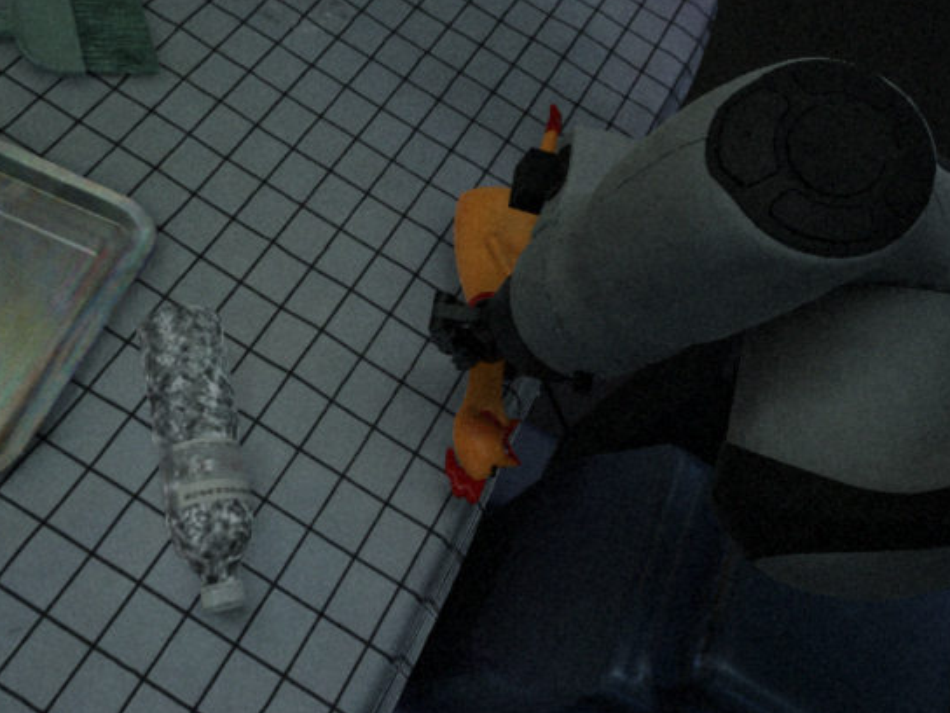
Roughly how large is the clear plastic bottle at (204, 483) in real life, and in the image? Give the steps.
Real span ≈ 18.8 cm
Edge pixels: (175, 305), (221, 581)
Span in pixels = √((221 − 175)² + (581 − 305)²) = 280 px
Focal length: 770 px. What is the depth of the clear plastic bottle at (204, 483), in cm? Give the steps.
Depth = focal length × real span ÷ span in pixels = 770 × 18.8 ÷ 280 = 51.7 cm
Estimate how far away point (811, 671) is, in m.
0.562
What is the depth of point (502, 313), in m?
0.437
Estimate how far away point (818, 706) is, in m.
0.553
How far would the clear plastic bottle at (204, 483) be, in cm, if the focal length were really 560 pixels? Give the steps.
Depth = focal length × real span ÷ span in pixels = 560 × 18.8 ÷ 280 = 37.6 cm
